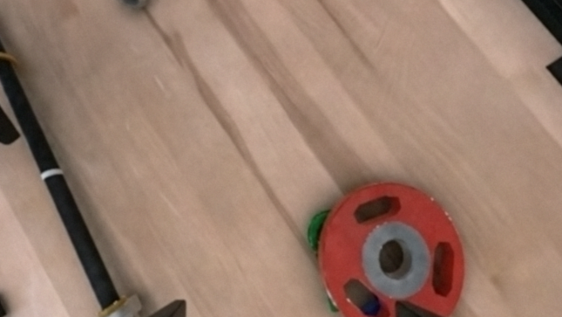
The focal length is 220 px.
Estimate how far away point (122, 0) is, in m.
0.174
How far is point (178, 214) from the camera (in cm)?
17.3
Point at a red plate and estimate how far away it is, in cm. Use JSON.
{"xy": [359, 253], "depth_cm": 13.7}
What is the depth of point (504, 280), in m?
0.150
